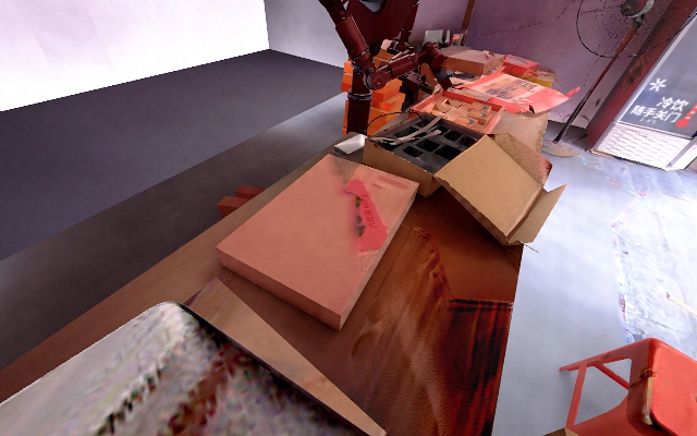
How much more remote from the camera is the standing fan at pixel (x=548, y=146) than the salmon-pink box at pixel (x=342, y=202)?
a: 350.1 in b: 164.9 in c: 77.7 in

c: 77.7 in

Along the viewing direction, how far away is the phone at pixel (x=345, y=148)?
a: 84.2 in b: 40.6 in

b: 40.6 in

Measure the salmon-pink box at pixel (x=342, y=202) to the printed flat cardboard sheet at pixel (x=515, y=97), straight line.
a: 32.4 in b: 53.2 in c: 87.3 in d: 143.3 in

b: 53.2 in

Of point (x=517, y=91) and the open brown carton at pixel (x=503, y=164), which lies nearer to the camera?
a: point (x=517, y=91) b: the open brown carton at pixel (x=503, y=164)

b: the open brown carton at pixel (x=503, y=164)

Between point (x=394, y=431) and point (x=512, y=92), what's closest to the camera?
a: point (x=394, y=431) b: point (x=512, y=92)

a: point (x=394, y=431)

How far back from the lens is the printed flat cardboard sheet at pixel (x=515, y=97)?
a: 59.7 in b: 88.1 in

a: 59.7 in

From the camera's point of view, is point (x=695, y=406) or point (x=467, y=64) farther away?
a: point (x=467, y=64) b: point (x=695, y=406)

a: point (x=467, y=64)

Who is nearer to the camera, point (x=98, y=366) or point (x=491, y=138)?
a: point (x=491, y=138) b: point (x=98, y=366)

b: point (x=98, y=366)

